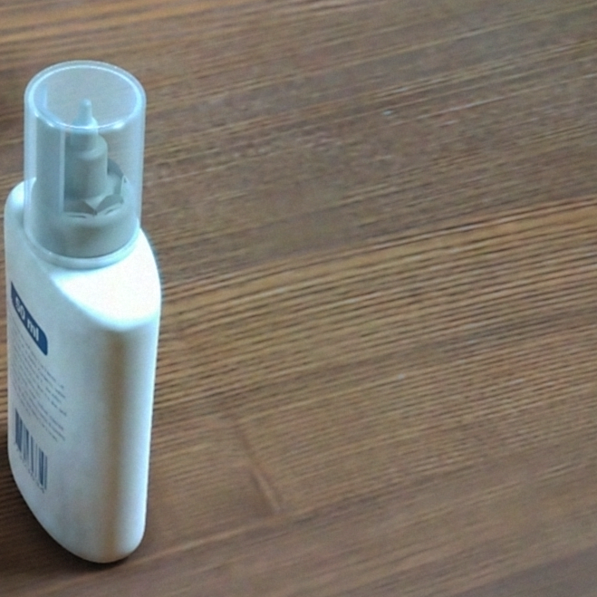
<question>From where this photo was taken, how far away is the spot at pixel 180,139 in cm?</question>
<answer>84.6 cm</answer>
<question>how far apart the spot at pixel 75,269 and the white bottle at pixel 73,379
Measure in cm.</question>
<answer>3.0 cm</answer>
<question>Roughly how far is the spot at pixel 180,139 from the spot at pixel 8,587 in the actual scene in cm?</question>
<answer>20.6 cm</answer>
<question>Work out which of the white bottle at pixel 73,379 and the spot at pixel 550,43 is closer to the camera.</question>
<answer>the white bottle at pixel 73,379</answer>
